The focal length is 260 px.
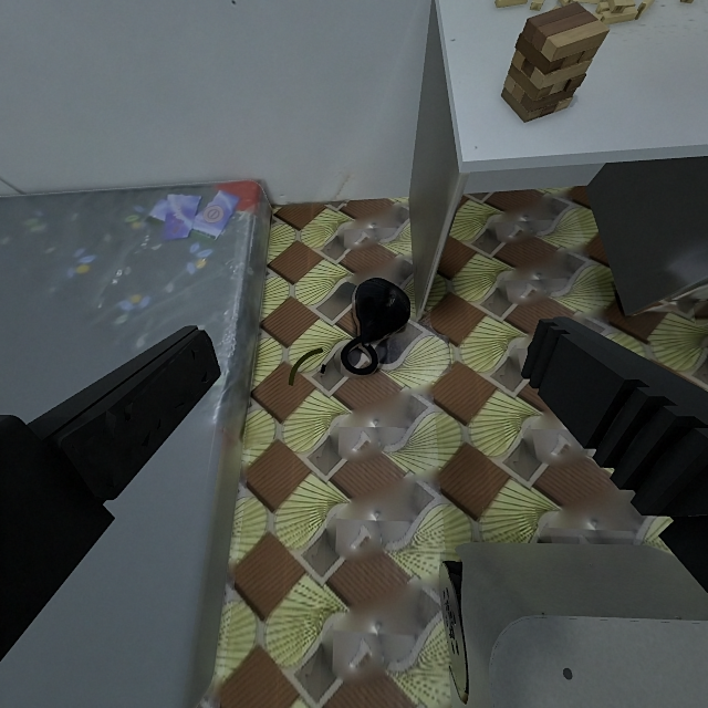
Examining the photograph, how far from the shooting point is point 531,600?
0.407 metres

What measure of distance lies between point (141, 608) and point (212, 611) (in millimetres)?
152

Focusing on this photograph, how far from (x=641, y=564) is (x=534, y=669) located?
0.350 m

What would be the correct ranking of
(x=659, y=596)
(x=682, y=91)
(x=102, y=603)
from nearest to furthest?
1. (x=682, y=91)
2. (x=659, y=596)
3. (x=102, y=603)

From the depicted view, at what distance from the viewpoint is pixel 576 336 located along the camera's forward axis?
2.08 inches

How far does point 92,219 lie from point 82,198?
0.418 feet

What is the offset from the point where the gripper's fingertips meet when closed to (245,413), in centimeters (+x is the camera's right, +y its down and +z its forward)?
(-33.7, 18.2, 72.6)

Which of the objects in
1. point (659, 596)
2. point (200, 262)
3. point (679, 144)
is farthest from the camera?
point (200, 262)

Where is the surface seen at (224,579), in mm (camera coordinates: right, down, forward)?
(-338, 586, 675)

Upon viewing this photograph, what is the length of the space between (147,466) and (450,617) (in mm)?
780

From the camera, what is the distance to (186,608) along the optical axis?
0.572 m

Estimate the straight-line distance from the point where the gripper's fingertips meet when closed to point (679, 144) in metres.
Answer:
0.571

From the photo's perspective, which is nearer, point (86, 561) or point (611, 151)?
point (611, 151)

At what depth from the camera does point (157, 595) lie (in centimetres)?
58.2

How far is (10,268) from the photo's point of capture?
0.901 m

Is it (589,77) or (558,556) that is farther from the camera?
(558,556)

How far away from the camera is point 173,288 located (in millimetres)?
823

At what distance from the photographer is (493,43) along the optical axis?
428 mm

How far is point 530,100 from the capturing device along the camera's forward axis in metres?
0.350

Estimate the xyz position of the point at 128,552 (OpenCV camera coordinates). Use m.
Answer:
(-0.531, 0.468, 0.612)

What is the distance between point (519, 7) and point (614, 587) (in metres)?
1.007

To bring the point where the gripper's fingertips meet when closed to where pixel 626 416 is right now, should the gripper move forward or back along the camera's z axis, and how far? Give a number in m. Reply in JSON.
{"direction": "back", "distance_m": 0.028}

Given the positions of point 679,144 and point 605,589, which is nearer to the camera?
point 679,144

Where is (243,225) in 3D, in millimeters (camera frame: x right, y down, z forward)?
(-371, -435, 875)

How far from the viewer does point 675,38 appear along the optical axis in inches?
15.68

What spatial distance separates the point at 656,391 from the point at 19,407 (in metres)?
1.236

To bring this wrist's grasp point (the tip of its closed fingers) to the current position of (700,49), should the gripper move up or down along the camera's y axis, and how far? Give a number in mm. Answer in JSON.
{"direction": "up", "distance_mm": 453}
